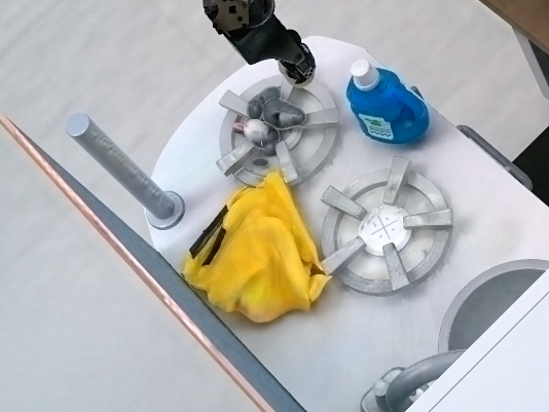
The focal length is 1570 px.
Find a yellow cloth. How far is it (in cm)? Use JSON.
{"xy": [247, 246], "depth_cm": 149.3}
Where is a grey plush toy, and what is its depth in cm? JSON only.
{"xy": [273, 106], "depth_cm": 156.8}
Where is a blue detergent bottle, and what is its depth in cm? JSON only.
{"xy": [388, 109], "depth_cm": 148.0}
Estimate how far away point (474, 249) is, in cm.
147.2
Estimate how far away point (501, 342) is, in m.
1.024
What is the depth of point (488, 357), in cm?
102.2
